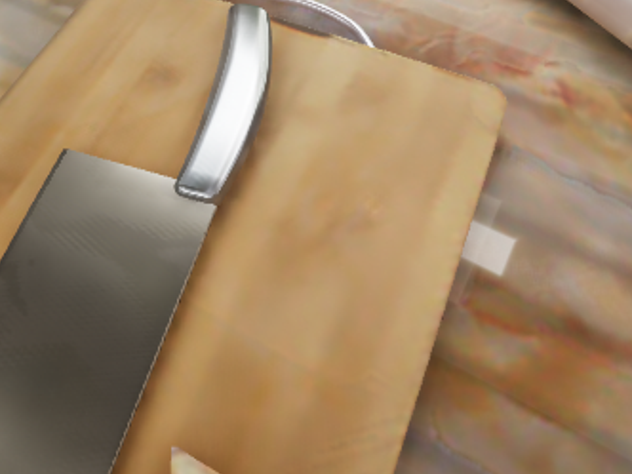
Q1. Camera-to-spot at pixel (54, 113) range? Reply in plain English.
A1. The camera is 0.185m from the spot at pixel (54, 113).

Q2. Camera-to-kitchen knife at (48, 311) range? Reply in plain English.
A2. Approximately 0.139m.

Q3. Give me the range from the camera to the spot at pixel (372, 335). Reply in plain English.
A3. 0.172m, roughly.

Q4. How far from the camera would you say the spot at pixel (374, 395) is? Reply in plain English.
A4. 0.162m from the camera.

